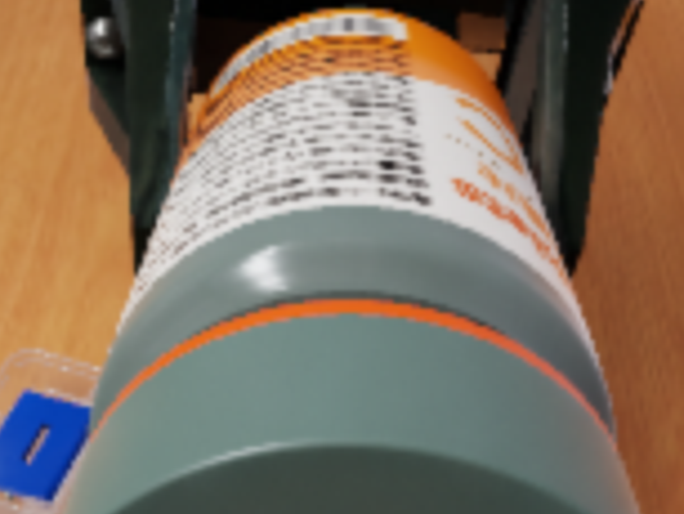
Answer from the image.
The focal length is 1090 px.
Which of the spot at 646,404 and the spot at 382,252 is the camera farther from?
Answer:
I'd go with the spot at 646,404.
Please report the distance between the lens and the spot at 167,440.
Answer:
Approximately 7.8 centimeters.
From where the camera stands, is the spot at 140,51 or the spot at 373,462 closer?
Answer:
The nearer one is the spot at 373,462.
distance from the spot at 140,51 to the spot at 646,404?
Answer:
Approximately 25.2 centimeters.
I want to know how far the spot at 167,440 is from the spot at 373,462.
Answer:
Somewhere around 1.5 centimeters.
